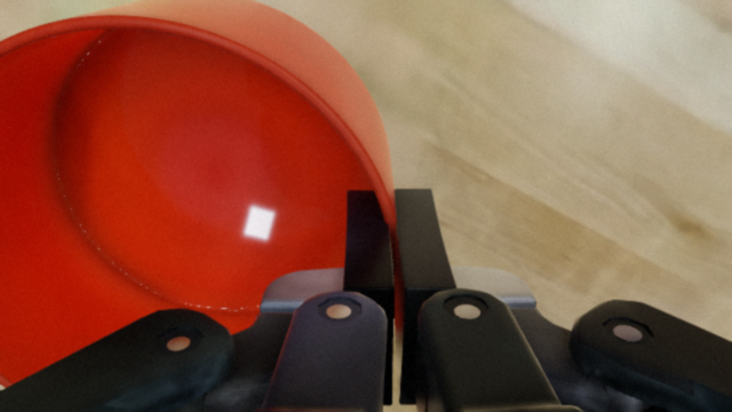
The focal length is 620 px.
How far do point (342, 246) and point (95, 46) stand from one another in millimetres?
74

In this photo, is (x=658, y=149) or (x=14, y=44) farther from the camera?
(x=658, y=149)

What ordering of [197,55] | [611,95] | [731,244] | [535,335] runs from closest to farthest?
1. [535,335]
2. [197,55]
3. [611,95]
4. [731,244]

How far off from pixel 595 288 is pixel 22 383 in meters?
0.222

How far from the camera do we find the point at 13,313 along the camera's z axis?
130mm

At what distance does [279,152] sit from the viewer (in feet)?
0.487

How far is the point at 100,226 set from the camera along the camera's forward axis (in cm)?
15.9

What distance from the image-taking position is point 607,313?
0.075 metres

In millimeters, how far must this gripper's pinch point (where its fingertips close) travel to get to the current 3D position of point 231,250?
55

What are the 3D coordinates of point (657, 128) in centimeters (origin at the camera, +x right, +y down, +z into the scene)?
(10.2, -2.7, 21.7)

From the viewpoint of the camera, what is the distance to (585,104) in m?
0.215

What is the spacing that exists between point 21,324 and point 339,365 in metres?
0.095

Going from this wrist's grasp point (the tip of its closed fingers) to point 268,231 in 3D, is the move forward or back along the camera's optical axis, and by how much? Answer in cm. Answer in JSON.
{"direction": "forward", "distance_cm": 3.5}

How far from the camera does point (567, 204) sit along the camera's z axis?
23.1cm

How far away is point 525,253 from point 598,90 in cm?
6.7

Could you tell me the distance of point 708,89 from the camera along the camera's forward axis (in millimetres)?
211

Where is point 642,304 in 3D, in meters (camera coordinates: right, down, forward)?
(0.034, 0.012, 0.077)

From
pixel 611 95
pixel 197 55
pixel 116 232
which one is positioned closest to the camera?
pixel 197 55

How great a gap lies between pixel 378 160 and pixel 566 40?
128 millimetres

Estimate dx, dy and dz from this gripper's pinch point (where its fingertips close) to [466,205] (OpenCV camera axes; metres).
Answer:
(0.033, -0.006, 0.111)

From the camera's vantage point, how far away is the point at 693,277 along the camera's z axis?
0.792ft

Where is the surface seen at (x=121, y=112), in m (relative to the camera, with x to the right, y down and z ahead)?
(-0.057, -0.022, 0.146)

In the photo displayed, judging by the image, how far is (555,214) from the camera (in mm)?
233

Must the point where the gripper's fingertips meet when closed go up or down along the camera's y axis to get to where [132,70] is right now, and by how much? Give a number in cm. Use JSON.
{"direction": "up", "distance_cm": 3.7}

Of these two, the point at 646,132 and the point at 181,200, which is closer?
the point at 181,200

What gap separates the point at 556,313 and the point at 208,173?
16.1cm
